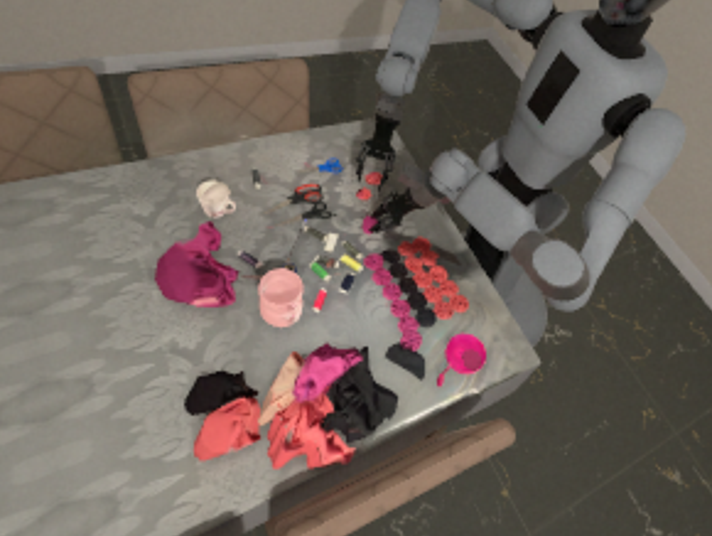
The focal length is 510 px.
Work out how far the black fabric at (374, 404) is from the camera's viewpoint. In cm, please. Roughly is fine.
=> 109 cm
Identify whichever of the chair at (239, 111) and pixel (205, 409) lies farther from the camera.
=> the chair at (239, 111)
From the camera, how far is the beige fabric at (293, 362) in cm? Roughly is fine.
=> 112 cm
